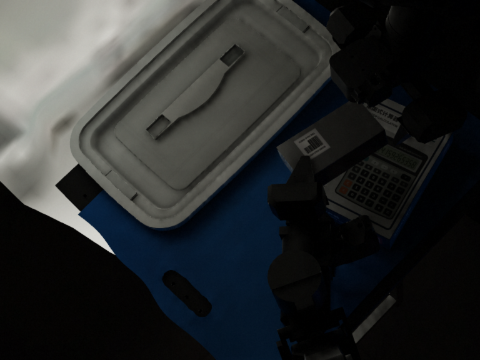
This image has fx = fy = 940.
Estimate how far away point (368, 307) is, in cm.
120.3
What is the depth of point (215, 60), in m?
1.371
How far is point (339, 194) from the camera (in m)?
1.226
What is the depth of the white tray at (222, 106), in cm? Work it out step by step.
Real size: about 38.9 cm
Edges: (109, 194), (301, 7)
Size in the image = sqrt((301 - 109)^2 + (194 - 7)^2) = 268 px
Depth = focal length * real size / size in the image = 940 * 38.9 / 268 = 136.4 cm
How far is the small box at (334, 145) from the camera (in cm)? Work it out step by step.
Real size: about 7.1 cm
Edges: (318, 121), (349, 169)
Size in the image = sqrt((349 - 318)^2 + (169 - 121)^2) = 57 px
Depth = focal length * real size / size in the image = 940 * 7.1 / 57 = 117.1 cm
